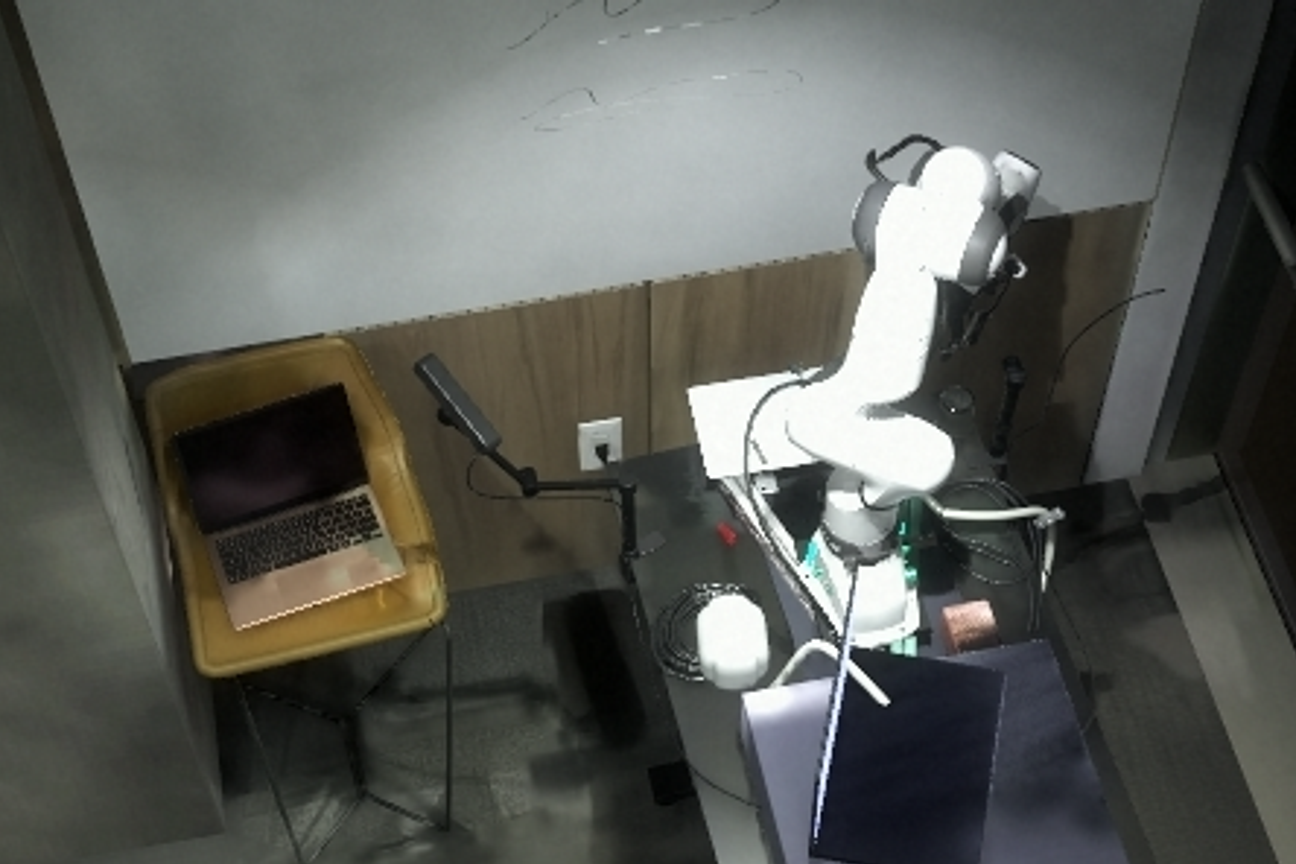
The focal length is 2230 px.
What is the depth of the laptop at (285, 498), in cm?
382.1
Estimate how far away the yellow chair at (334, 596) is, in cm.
376.0
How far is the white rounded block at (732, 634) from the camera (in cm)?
364.5
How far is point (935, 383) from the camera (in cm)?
435.5
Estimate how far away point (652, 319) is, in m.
4.042
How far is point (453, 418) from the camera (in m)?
3.320
